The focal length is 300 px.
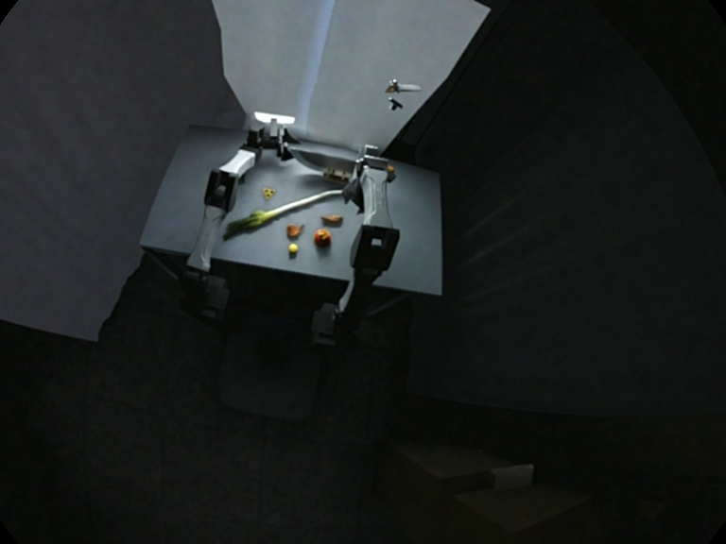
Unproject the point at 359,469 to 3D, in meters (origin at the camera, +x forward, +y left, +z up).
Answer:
(1.545, 0.020, -1.184)

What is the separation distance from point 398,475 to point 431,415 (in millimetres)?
624

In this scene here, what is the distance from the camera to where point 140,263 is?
5.065 ft

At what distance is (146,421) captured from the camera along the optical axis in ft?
4.25

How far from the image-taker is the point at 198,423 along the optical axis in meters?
1.39

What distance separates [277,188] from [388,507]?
5.197 feet

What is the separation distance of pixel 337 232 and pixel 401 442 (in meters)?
1.16

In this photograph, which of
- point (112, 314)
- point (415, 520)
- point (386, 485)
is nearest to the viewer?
point (415, 520)

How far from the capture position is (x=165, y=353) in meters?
1.45

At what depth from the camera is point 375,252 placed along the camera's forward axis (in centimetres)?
71.4

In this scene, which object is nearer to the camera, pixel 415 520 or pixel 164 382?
pixel 415 520

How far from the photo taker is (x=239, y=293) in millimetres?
1676

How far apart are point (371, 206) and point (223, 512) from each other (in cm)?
186.1

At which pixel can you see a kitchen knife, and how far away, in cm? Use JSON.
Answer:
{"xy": [316, 164], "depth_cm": 111.5}

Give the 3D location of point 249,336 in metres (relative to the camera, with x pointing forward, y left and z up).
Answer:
(1.401, 0.562, -0.320)

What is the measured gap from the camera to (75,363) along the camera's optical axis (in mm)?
1231

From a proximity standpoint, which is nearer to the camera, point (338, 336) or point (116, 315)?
point (338, 336)

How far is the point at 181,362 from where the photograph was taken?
4.808 feet

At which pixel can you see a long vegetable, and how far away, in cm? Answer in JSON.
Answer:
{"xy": [233, 226], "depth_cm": 100.6}
